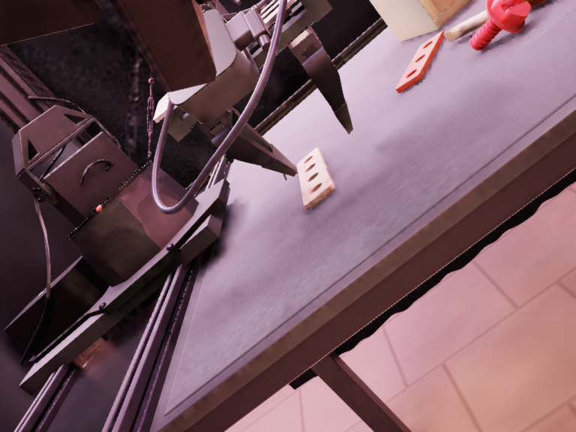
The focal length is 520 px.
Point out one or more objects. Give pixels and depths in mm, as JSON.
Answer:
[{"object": "red slotted toy screw", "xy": [499, 10], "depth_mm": 385}, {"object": "screwdriver", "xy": [456, 31], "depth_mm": 487}, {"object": "light wooden strip", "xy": [314, 176], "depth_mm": 474}]

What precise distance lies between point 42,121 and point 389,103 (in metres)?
0.355

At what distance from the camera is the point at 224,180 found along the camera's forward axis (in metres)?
0.616

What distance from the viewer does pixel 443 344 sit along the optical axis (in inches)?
55.08

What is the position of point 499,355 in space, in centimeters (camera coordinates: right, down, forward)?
(49.7, 32.9, 123.3)

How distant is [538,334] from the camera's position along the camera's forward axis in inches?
47.25

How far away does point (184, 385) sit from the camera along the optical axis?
32.3cm

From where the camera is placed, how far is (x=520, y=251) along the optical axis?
147.2 centimetres

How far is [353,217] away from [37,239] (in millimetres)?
542

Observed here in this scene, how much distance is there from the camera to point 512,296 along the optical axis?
4.447 ft

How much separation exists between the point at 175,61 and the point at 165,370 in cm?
30.6

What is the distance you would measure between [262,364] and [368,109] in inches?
13.36

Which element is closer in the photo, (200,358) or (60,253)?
(200,358)

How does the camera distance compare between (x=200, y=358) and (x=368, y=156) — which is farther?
(x=368, y=156)

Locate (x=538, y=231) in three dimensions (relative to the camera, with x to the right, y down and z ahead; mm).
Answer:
(711, 44, 1485)

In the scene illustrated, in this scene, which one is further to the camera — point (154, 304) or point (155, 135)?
point (155, 135)

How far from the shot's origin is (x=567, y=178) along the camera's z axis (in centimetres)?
108.4

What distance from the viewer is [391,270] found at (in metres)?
0.274
